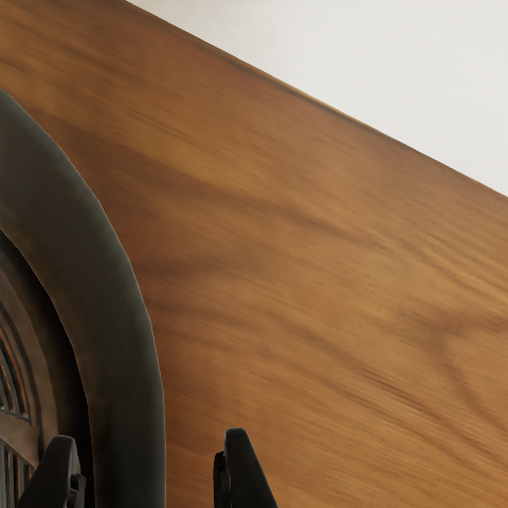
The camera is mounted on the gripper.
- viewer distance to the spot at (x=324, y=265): 16.8 inches
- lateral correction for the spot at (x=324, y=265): Right
